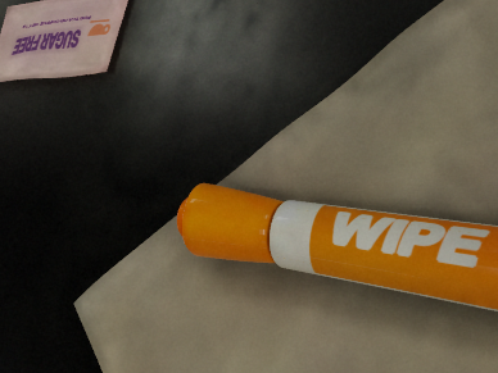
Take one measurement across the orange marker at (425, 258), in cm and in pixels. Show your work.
Physical size ≈ 1.6 cm
Edge pixels: (418, 294), (434, 218)
Apparent size = √((434 - 418)² + (294 - 218)²) = 78 px
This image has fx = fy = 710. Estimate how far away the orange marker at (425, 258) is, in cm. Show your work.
Distance from the camera = focal length × physical size / apparent size = 710 × 1.6 / 78 = 14.6 cm
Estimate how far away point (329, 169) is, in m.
0.182
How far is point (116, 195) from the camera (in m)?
0.220
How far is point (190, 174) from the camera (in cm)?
20.8
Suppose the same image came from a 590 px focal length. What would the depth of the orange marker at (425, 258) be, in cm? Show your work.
Distance from the camera = focal length × physical size / apparent size = 590 × 1.6 / 78 = 12.1 cm
